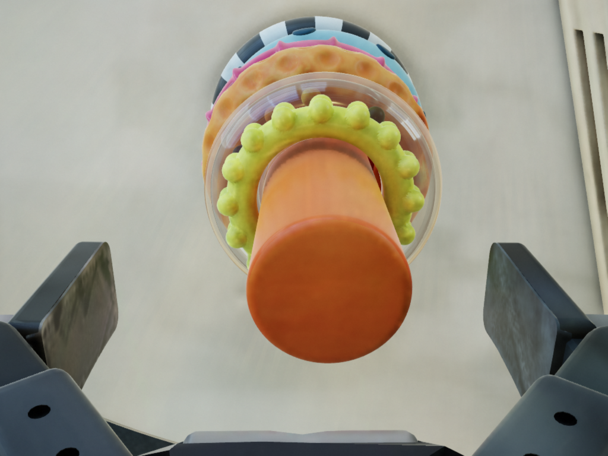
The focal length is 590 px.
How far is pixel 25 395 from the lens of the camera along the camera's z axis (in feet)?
0.234

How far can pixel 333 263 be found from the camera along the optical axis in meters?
0.134

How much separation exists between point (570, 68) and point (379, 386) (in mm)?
218

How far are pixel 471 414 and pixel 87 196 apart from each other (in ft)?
0.909

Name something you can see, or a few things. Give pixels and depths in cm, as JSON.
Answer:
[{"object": "orange rod", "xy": [328, 260], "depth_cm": 13.4}, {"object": "lime green ring", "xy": [268, 141], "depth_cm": 18.3}]

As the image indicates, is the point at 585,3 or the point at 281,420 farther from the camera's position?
the point at 281,420

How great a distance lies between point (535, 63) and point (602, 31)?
4.9cm

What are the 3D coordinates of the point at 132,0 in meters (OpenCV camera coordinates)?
(-0.085, -0.113, 0.294)

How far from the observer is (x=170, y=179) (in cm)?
32.9

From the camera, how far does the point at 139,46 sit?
30.2 cm

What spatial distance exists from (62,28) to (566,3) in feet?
0.814

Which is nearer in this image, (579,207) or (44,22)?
(44,22)

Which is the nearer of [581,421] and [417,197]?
[581,421]

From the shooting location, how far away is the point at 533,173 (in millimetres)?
328

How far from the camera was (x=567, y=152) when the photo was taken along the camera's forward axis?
0.324 metres

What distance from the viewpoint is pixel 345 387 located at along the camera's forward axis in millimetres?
383

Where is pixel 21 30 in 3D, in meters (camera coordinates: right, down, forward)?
(-0.142, -0.099, 0.299)

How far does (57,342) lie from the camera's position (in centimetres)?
10.5
